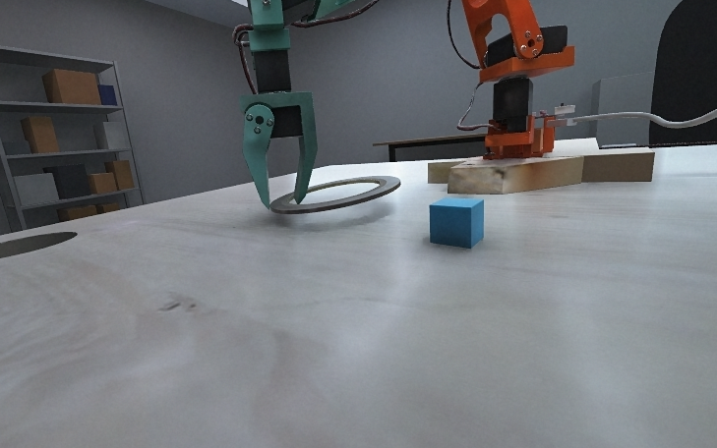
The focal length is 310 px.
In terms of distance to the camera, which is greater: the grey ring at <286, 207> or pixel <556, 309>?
The grey ring at <286, 207>
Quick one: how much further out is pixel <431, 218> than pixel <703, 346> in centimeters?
7.2 cm
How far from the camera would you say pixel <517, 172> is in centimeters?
26.9 cm
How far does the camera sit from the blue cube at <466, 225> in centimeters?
15.1 cm
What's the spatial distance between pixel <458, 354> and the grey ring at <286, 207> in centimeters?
15.6 cm
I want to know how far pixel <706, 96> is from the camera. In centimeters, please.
101.1 cm
